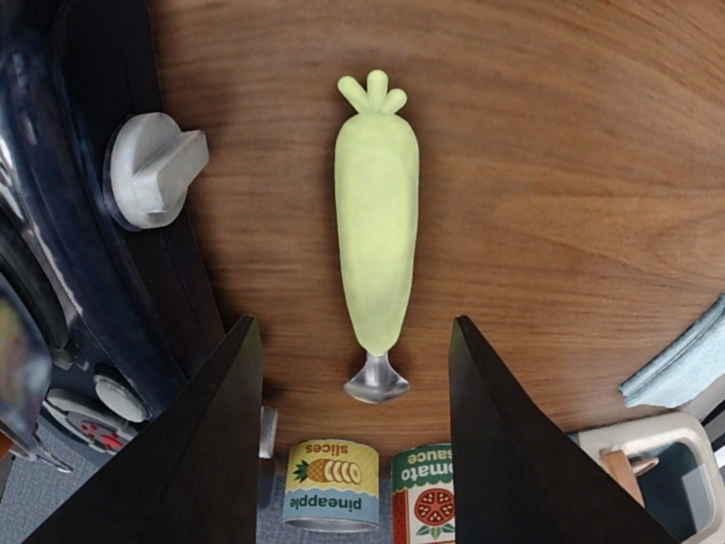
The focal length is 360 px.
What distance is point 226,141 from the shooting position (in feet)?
0.292

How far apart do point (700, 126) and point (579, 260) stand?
0.231ft

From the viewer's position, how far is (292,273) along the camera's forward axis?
121mm

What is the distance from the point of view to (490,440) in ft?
0.160

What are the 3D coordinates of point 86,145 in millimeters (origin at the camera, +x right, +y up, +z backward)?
(-53, 24, -51)

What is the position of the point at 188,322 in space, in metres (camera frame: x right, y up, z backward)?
(-0.055, -0.016, -0.102)

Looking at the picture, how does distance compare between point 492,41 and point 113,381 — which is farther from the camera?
point 113,381

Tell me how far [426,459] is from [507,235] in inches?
6.97

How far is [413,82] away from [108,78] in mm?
70

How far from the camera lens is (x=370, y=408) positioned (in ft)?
0.614

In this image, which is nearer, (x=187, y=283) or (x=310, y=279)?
(x=187, y=283)

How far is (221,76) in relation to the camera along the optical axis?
0.077 metres

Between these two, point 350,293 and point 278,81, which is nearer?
point 278,81

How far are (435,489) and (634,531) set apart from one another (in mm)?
208

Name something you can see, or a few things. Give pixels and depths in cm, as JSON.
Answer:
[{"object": "light blue towel", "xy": [674, 368], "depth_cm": 15.5}, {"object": "spoon", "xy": [378, 227], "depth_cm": 8.9}]

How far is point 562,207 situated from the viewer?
101mm

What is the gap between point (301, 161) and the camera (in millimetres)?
94

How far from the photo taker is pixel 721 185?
0.288 feet
